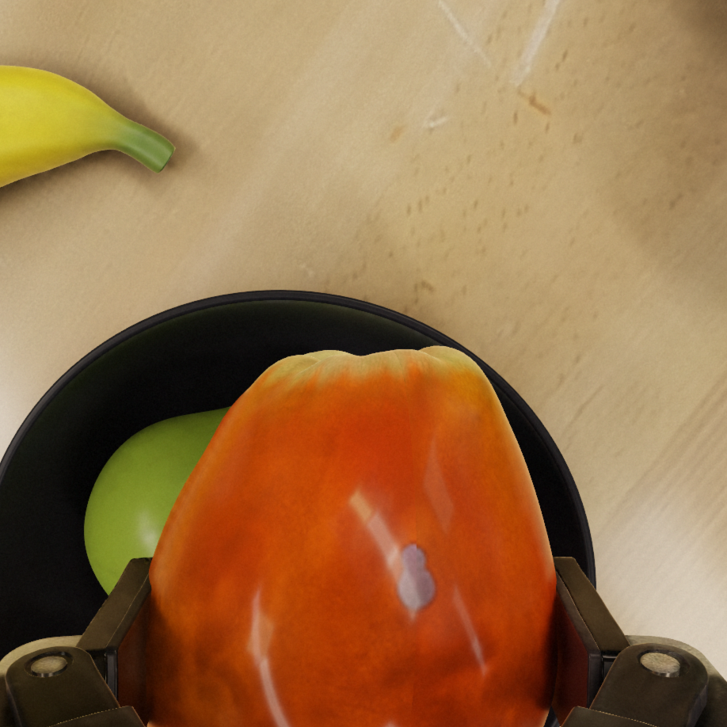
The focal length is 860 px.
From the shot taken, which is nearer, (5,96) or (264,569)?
(264,569)

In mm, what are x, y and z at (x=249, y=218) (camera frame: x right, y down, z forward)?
(-37, -47, 279)

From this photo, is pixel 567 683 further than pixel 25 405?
No

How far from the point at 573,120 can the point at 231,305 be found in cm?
12.9

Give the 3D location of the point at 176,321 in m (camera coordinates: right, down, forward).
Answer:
(-0.050, -0.011, 0.228)

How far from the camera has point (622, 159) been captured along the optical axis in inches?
10.88

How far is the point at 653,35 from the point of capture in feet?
0.883

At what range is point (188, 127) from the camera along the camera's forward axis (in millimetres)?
273

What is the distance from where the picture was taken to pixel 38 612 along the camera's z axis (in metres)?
0.258

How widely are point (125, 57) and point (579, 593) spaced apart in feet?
0.703

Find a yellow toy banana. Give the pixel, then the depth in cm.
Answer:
(51, 117), 24.7 cm

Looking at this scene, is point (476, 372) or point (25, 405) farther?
point (25, 405)

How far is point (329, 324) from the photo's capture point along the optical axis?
0.258 metres

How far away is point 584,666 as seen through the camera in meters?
0.128

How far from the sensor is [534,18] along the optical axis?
0.268 metres

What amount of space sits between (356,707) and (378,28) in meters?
0.211

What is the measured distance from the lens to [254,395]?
0.147 m

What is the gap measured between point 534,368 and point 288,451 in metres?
0.169
